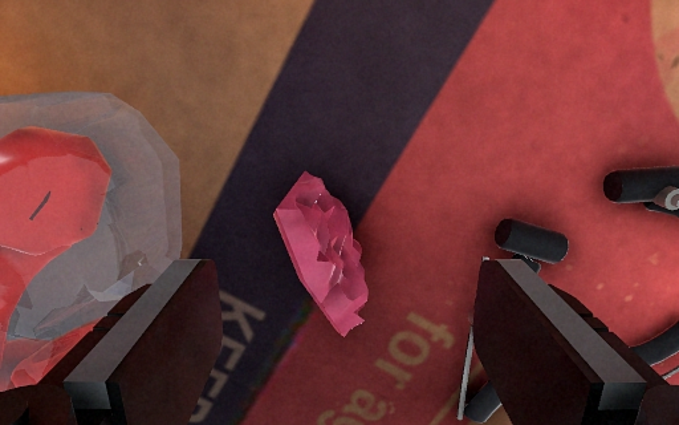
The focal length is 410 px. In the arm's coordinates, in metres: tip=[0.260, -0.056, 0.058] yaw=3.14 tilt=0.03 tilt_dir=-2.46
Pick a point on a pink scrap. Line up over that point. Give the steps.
Pink scrap: at (312, 233)
Spot straight below the gripper: (340, 207)
Gap right in the image ≈ -0.009 m
Gap up in the image ≈ 0.002 m
Image right, in the arm's axes = (cos(yaw), sin(yaw)) = (cos(3.14), sin(3.14)) = (-1.000, 0.002)
Image up, in the arm's axes = (-sin(yaw), cos(yaw)) = (-0.002, -1.000)
Move = gap right × image right + gap up × image up = -0.009 × (-1.000, 0.002) + 0.002 × (-0.002, -1.000) = (0.009, -0.002) m
New position = tip + move = (0.260, -0.056) + (0.009, -0.002) = (0.269, -0.058) m
Distance to move = √(0.009² + (-0.002)²) = 0.009 m
Already lined up (within 0.02 m)? 0.009 < 0.02, so yes
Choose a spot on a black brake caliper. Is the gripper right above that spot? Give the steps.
Black brake caliper: at (653, 187)
Spot straight below the gripper: (340, 207)
Gap right in the image ≈ 0.113 m
Gap up in the image ≈ 0.007 m
Image right, in the arm's axes = (cos(yaw), sin(yaw)) = (cos(3.14), sin(3.14)) = (-1.000, 0.002)
Image up, in the arm's axes = (-sin(yaw), cos(yaw)) = (-0.002, -1.000)
Move = gap right × image right + gap up × image up = 0.113 × (-1.000, 0.002) + 0.007 × (-0.002, -1.000) = (-0.113, -0.007) m
New position = tip + move = (0.260, -0.056) + (-0.113, -0.007) = (0.147, -0.063) m
Distance to move = √((-0.113)² + (-0.007)²) = 0.113 m
Lined up (within 0.02 m)? 0.113 ≥ 0.02, so no
